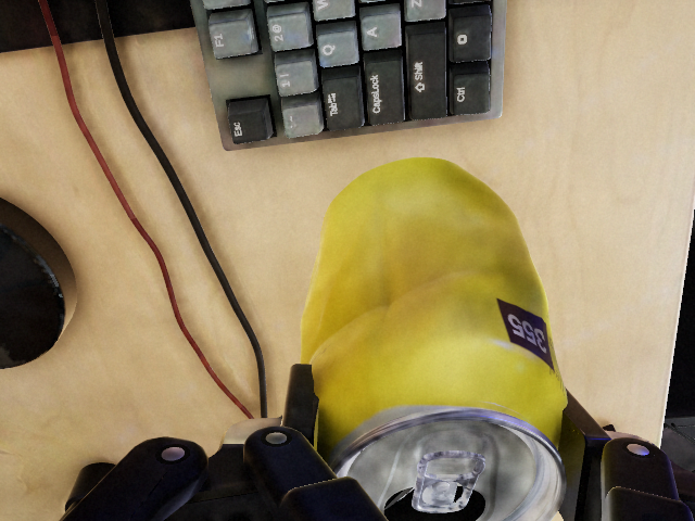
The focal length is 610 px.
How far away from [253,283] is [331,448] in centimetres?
24.1

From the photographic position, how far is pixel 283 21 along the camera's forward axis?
0.246 meters

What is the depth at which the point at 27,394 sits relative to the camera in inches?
16.41

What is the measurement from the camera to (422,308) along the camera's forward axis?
14.4 cm

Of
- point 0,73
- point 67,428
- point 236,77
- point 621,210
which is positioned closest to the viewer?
point 236,77

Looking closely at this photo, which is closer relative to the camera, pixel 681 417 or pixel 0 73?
pixel 0 73

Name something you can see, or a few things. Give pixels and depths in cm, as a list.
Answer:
- black cable [169, 169]: 31.7 cm

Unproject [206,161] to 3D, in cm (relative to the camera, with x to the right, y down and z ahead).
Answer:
(-7.4, -5.3, 32.2)

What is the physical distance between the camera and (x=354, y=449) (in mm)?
122

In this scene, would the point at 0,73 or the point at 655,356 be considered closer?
the point at 0,73

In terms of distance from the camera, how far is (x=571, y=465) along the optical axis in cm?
13.2

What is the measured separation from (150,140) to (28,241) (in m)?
0.090

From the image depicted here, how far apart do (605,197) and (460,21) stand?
0.139 meters

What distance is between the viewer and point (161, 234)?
34.7 centimetres

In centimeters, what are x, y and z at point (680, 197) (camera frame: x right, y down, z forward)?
(18.2, -3.5, 33.2)

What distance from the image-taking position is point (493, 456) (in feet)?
0.433

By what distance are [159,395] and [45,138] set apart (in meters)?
0.188

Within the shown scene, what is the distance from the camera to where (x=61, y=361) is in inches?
15.76
